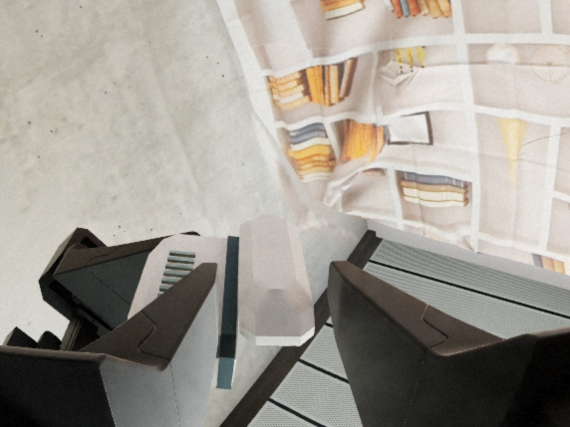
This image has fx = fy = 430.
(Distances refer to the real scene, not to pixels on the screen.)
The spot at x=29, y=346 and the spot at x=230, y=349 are 11.8 cm apart.
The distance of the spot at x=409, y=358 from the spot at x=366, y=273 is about 3.4 cm.
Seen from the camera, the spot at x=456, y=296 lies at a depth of 172.1 cm.
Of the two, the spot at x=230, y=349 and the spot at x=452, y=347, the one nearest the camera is the spot at x=452, y=347.
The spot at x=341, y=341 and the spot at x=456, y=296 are 180.2 cm apart.
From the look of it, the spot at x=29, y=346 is 16.7 cm from the camera.
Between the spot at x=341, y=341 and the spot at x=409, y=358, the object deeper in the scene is the spot at x=341, y=341.
